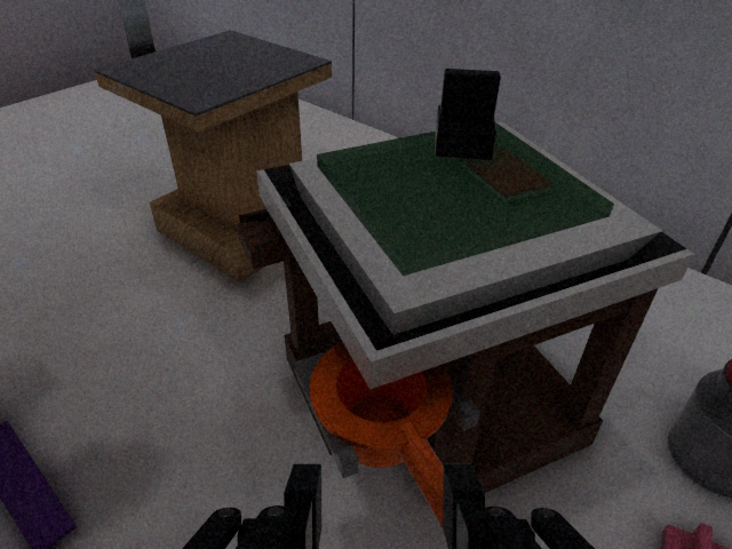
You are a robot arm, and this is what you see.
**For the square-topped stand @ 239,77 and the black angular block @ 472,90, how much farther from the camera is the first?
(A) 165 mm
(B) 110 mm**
(B) 110 mm

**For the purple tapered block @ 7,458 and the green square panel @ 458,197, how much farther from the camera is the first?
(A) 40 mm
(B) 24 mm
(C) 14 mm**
(A) 40 mm

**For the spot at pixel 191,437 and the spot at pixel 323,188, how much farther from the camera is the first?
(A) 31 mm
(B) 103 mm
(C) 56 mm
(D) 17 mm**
(C) 56 mm

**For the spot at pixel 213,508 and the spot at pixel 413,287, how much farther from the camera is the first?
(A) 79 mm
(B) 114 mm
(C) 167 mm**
(A) 79 mm

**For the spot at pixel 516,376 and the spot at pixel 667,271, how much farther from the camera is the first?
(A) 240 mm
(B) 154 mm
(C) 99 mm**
(C) 99 mm

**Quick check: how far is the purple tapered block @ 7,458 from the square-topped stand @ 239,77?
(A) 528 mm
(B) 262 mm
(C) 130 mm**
(B) 262 mm

